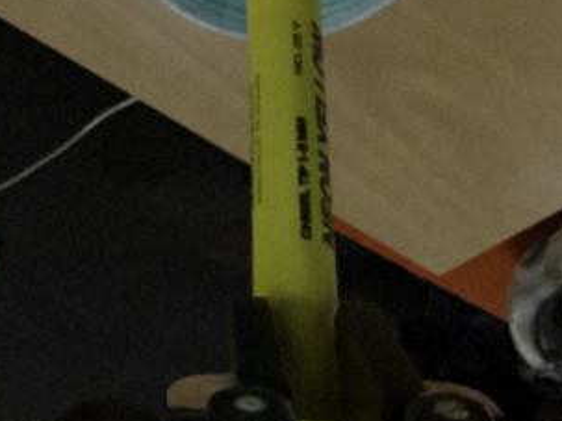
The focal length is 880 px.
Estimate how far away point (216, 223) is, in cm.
175.9
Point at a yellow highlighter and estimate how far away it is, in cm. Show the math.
Location: (284, 136)
Opposite edges: (250, 129), (328, 128)
Size in pixels = √((328 - 250)² + (129 - 128)²) = 78 px
True size ≈ 1.7 cm
Distance from the camera = focal length × true size / size in pixels = 880 × 1.7 / 78 = 19.2 cm
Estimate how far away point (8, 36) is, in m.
1.40
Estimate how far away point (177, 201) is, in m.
1.71
